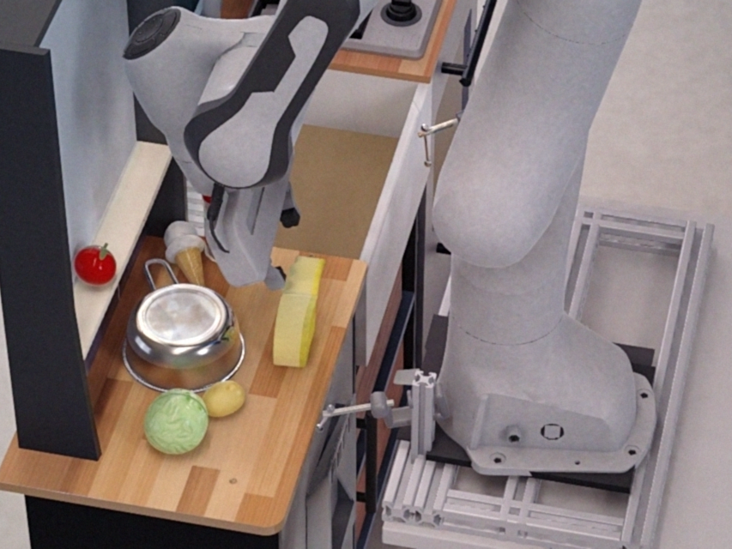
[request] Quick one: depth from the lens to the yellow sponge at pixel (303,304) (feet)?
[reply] 9.2 feet
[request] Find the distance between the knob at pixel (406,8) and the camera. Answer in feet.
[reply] 10.7 feet
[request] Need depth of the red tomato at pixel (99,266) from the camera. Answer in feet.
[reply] 8.9 feet
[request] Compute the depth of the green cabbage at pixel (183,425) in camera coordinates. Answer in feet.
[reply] 8.9 feet
